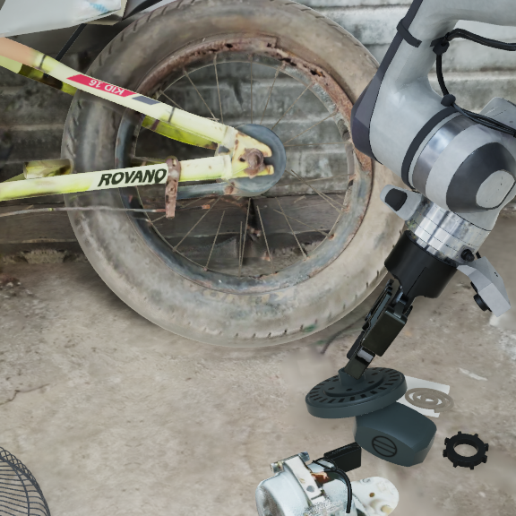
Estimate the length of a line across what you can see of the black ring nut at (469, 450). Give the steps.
True size ≈ 4.5 cm
Opposite edges: (446, 447), (485, 453)
Size in pixels = √((485 - 446)² + (453 - 447)²) = 39 px
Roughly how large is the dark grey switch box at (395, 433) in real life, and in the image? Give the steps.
True size ≈ 8.8 cm
Opposite edges: (360, 415), (429, 450)
Size in pixels = √((429 - 360)² + (450 - 415)²) = 77 px
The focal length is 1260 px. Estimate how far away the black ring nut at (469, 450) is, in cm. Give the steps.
Depth = focal length · true size / size in pixels = 1260 · 4.5 / 39 = 145.4 cm
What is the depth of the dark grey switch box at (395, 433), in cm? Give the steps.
Depth = focal length · true size / size in pixels = 1260 · 8.8 / 77 = 144.0 cm
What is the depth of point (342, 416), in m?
1.436
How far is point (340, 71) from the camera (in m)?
1.624
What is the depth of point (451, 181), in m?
1.286
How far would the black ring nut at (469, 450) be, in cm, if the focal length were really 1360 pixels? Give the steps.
Depth = focal length · true size / size in pixels = 1360 · 4.5 / 39 = 156.9 cm
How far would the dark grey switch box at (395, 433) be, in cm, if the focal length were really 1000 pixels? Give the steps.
Depth = focal length · true size / size in pixels = 1000 · 8.8 / 77 = 114.3 cm
